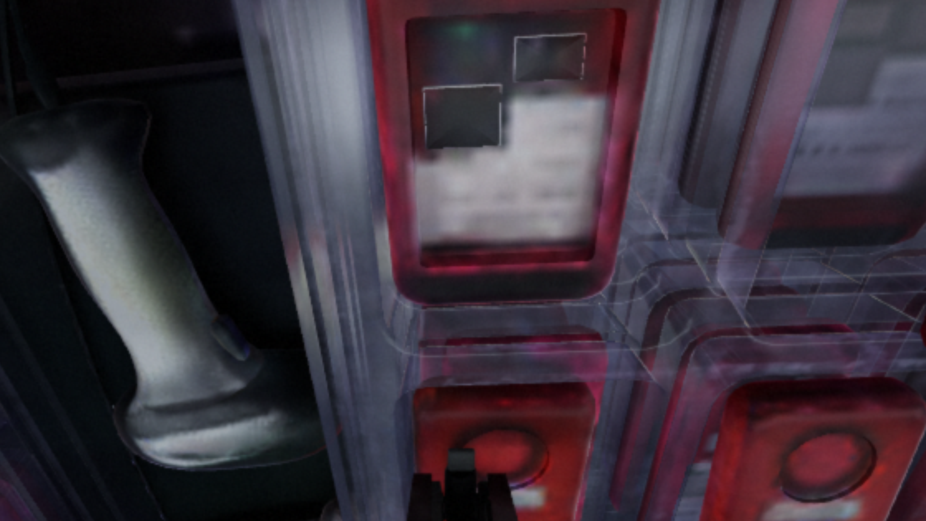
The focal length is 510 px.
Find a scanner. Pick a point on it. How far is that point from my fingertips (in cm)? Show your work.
Where the fingertips would meet: pixel (458, 501), depth ≈ 12.1 cm
Scanner: pixel (71, 157), depth ≈ 15.9 cm
Ahead = object depth - fingertip depth = 15.9 - 12.1 = 3.8 cm
Right of the fingertips ≈ -11.9 cm
Down from the fingertips ≈ -9.1 cm
Straight-line distance = √(ahead² + right² + down²) = √(3.8² + (-11.9)² + (-9.1)²) = 15.5 cm
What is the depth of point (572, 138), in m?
0.102
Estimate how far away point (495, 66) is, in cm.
9.5
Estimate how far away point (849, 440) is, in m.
0.140
